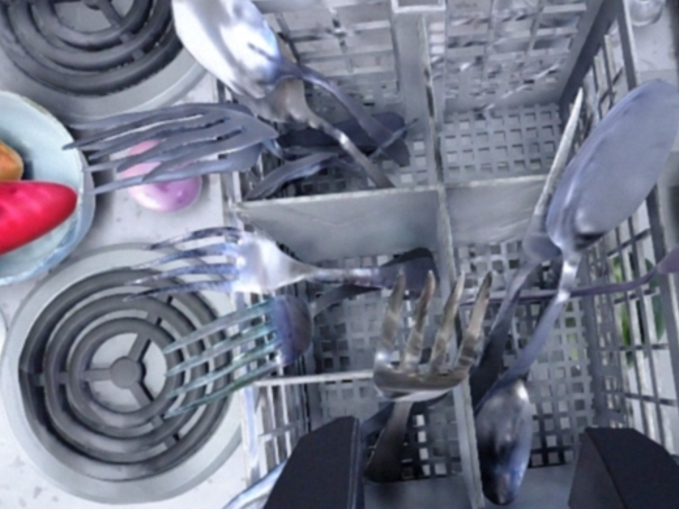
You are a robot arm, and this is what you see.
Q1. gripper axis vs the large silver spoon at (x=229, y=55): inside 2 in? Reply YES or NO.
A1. NO

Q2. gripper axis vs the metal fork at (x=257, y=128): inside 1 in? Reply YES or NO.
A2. NO

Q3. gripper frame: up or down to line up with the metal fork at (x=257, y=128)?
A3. up

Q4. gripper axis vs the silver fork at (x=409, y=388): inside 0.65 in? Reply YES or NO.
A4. NO

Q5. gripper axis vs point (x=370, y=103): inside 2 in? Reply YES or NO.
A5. YES

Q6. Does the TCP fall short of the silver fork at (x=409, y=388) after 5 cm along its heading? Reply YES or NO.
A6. YES

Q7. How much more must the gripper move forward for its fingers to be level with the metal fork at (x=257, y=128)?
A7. 10 cm

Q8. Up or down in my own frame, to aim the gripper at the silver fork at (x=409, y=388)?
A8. down

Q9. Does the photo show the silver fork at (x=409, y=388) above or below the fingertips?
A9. above

